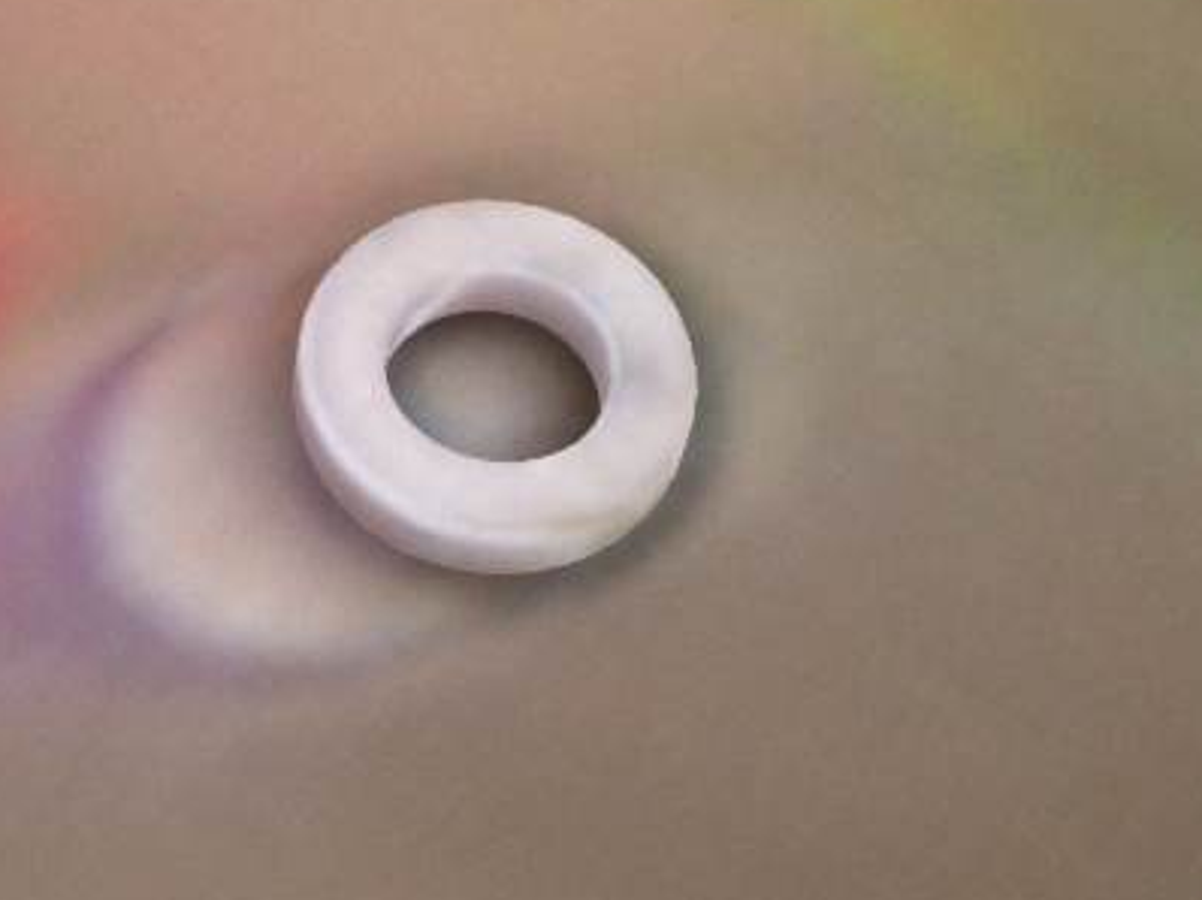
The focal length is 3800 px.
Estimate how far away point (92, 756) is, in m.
0.32
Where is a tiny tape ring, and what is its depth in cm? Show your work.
Location: (581, 270)
Opposite edges: (302, 323), (681, 449)
Span in pixels = sqrt((681 - 302)^2 + (449 - 323)^2) = 399 px
Physical span ≈ 3.6 cm
Depth = focal length * physical span / span in pixels = 3800 * 3.6 / 399 = 34.3 cm
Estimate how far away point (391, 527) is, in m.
0.33
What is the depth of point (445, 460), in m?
0.33
